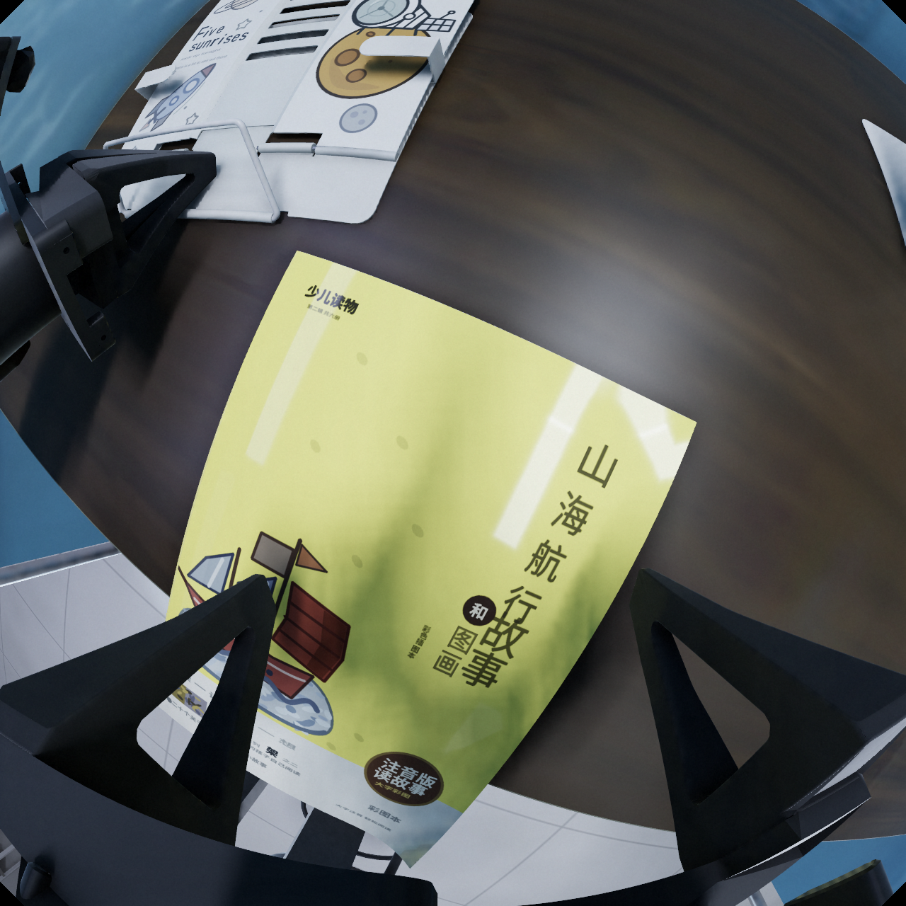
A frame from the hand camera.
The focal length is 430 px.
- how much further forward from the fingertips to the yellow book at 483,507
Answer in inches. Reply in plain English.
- Projected onto the approach axis, the distance from the fingertips to the yellow book at 483,507 comes to 1.7 inches.
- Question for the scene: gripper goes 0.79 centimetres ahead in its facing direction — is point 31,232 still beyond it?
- yes
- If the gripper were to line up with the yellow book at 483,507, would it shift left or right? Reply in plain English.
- Relative to the end effector, the yellow book at 483,507 falls on the right.
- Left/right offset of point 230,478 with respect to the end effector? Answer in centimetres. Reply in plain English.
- The horizontal offset in the image from the tool tip to point 230,478 is 8.8 centimetres to the left.
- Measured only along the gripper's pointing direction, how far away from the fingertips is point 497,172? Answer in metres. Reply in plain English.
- The axial distance from the jaws to point 497,172 is 0.108 metres.
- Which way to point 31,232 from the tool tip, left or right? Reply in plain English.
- The side of the gripper that point 31,232 is on is the left.
